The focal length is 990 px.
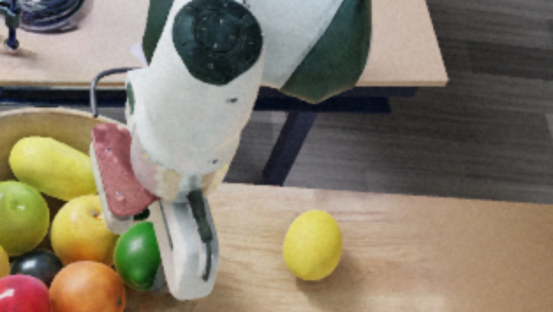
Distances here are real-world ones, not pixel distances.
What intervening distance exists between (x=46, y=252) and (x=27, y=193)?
6.5cm

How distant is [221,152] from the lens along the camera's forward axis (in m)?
0.807

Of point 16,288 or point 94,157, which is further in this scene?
point 16,288

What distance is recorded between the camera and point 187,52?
72.0cm

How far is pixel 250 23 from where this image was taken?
74.0cm

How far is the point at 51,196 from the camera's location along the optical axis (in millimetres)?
1092

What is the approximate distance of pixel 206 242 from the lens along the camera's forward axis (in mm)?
818

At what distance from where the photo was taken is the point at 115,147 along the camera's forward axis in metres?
0.868

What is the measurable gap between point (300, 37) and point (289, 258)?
0.381 m

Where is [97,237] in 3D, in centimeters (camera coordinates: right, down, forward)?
(-18.3, 8.3, 100.8)

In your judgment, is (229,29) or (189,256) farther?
(189,256)

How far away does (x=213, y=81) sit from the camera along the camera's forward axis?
0.723 m

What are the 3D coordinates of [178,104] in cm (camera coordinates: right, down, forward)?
(-7.3, -3.8, 74.4)

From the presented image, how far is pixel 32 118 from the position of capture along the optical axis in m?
1.058

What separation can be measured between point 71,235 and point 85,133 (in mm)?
129

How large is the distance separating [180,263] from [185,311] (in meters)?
0.141

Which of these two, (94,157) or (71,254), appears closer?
(94,157)

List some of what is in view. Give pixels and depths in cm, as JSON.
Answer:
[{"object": "yellow lemon", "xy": [312, 254], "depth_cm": 110.9}, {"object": "orange fruit", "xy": [74, 289], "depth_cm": 96.4}]
